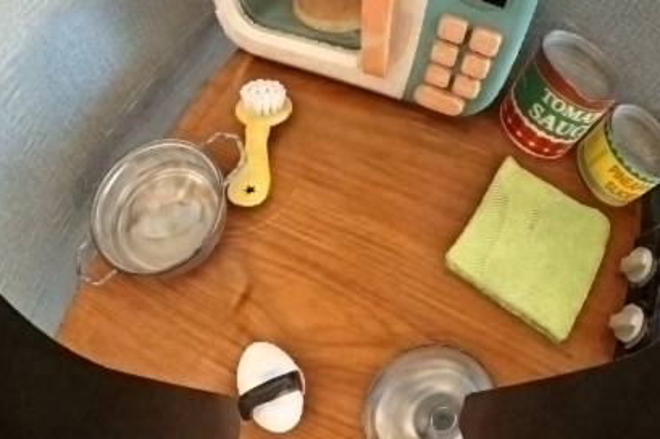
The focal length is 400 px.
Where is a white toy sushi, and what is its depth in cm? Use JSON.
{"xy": [267, 394], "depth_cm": 20.6}
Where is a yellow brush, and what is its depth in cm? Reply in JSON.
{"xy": [263, 104], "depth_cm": 26.1}
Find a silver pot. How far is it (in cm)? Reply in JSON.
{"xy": [157, 186], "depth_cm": 27.5}
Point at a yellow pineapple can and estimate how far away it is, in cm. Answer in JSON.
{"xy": [628, 129], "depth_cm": 24.2}
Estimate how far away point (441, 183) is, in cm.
27.7
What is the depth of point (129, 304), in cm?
25.4
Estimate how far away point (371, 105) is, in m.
0.293
